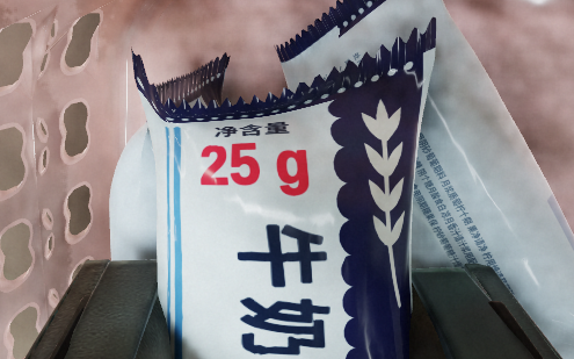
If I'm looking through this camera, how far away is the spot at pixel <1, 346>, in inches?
Maybe 5.0 in.
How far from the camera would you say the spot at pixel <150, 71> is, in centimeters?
It's 15.6 cm away.
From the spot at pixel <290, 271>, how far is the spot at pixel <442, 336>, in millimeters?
approx 24 mm
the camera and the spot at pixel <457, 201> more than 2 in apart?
Yes.
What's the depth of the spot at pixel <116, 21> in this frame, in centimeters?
Maybe 14.4 cm.
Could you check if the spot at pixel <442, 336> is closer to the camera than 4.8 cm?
No.
